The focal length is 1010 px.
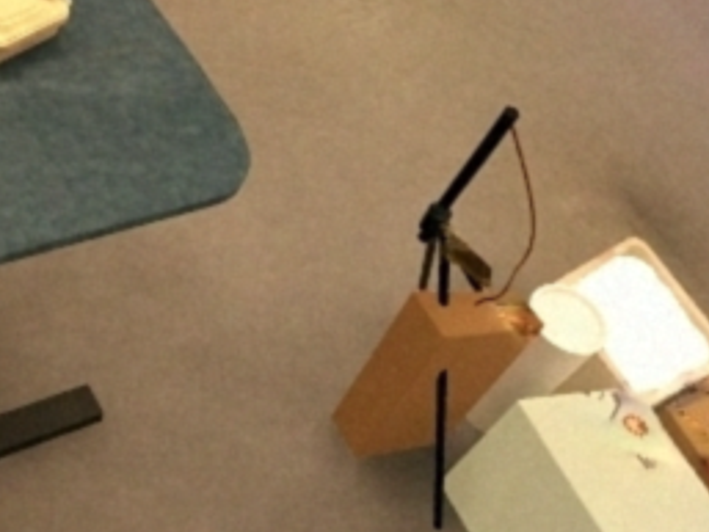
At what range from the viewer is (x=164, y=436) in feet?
5.929

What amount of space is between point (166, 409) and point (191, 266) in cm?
35.4

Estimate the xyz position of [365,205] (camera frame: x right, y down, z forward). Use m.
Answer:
(0.022, -0.137, 2.355)

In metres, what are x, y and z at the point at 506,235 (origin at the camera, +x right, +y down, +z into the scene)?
(0.352, -0.067, 2.448)

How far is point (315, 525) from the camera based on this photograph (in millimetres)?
1802

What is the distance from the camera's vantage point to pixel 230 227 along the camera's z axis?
2177 mm

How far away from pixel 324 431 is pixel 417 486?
0.680 ft

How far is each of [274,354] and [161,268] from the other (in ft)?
0.964

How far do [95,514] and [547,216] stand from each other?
1369 millimetres

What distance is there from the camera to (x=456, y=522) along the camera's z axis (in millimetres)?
1909

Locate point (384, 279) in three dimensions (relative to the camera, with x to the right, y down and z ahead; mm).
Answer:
(63, 32, 2232)

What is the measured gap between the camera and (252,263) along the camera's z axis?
7.005ft

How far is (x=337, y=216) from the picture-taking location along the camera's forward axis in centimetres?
230.4

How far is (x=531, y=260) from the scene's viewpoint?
7.951 feet

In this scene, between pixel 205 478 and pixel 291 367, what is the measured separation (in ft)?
1.035

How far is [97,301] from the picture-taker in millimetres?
1941

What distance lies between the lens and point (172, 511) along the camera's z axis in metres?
1.722

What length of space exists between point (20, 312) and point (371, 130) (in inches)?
40.41
